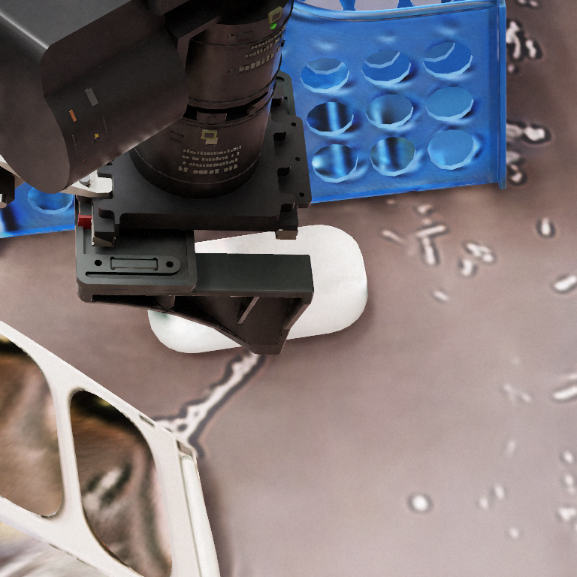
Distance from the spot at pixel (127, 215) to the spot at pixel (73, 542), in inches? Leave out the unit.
5.8
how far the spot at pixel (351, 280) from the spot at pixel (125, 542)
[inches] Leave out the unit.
6.9
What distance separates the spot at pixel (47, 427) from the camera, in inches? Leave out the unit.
27.6
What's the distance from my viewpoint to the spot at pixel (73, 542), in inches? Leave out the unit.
26.0
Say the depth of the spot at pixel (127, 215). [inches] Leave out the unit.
29.0
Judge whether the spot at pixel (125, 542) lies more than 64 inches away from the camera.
No
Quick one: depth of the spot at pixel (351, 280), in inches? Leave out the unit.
32.9
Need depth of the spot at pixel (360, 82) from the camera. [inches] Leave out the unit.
33.1
